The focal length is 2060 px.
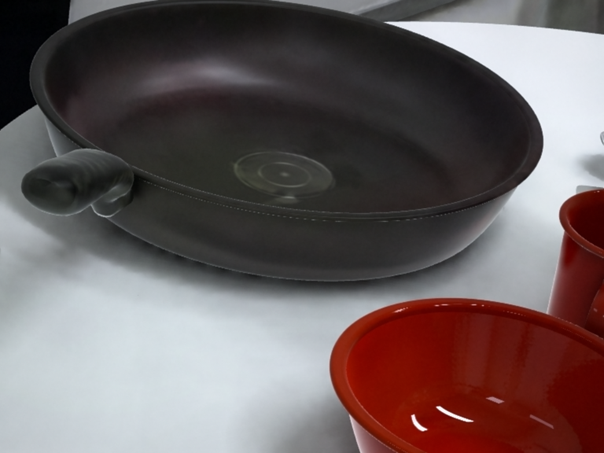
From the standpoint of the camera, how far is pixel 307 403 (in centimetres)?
106.8

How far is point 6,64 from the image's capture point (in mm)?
1639

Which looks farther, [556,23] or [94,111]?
[556,23]

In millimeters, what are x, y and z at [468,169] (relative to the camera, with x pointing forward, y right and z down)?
(1320, 106, -36)

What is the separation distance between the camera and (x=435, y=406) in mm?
1057

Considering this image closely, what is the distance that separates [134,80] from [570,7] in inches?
43.99

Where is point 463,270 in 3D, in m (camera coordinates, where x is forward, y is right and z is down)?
(1.223, 0.096, 0.026)

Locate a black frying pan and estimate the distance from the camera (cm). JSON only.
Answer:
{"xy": [407, 180], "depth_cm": 130.9}

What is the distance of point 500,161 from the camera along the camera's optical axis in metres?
1.298

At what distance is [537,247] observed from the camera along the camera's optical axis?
4.148 feet

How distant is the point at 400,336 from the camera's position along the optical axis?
41.12 inches

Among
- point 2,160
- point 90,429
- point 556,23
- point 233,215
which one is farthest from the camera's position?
point 556,23

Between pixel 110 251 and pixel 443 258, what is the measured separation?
0.196 m

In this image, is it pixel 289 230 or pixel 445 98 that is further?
pixel 445 98

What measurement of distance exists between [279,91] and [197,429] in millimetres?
413

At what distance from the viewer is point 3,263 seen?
1151mm

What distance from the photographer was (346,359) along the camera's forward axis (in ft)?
3.264
